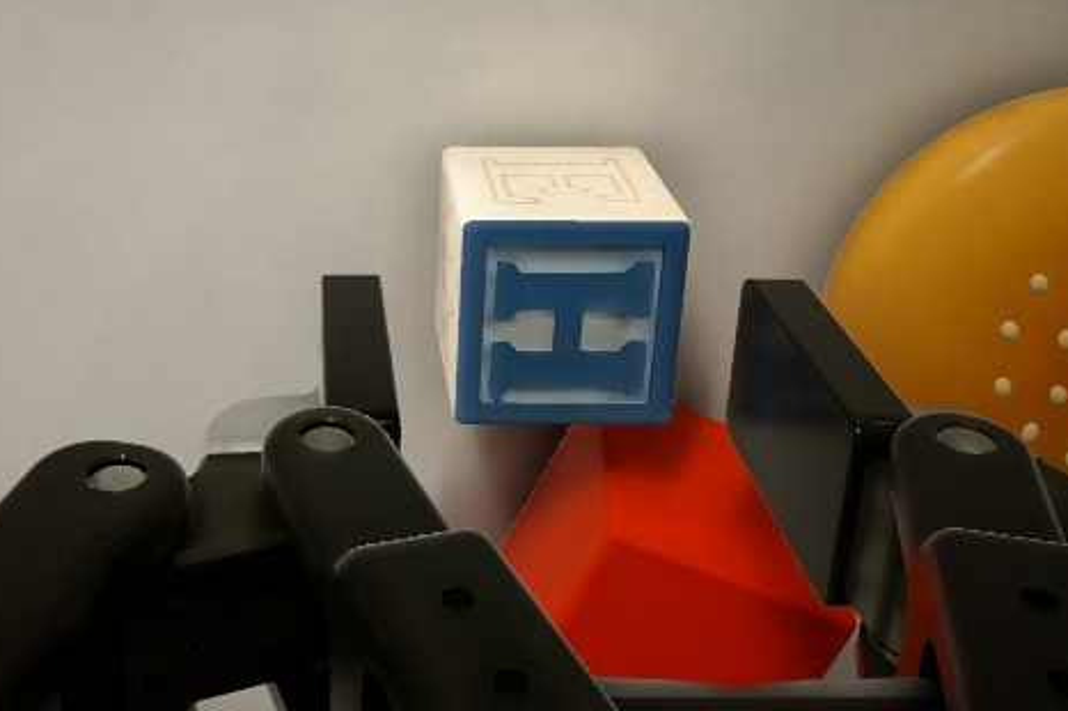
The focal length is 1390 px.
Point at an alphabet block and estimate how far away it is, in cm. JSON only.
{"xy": [516, 262], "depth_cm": 17.8}
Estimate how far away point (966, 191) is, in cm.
19.3
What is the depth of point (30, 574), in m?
0.105
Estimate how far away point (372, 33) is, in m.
0.198
